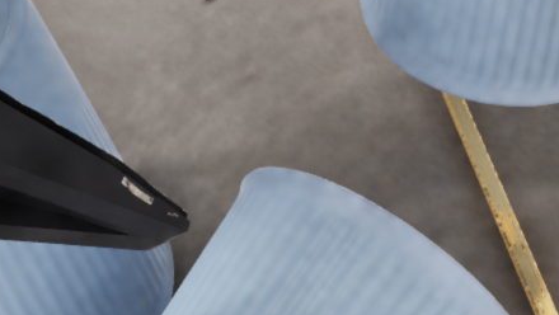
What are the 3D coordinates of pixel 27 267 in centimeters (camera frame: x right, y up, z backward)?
(-5.8, -2.5, -24.1)

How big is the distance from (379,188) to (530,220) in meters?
0.046

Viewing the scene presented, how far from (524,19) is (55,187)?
6.42 inches

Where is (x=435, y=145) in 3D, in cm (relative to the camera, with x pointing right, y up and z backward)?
(4.9, 0.4, -32.6)

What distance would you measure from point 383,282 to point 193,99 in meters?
0.154

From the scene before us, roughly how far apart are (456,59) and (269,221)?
0.085 metres

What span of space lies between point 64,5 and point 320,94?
10.4 centimetres

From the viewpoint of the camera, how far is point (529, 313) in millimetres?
287

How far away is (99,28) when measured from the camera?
37.0 centimetres

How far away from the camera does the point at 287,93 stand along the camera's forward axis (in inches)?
13.56

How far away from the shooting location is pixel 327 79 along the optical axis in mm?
347

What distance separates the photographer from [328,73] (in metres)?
0.349

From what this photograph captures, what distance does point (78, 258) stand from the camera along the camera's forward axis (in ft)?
0.823

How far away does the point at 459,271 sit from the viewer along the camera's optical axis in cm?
20.8

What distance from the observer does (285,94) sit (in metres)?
0.344

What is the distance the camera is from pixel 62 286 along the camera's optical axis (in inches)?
9.88

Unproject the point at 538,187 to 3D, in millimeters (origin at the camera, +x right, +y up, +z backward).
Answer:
(79, -9, -313)

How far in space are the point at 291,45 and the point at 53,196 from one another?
0.231m
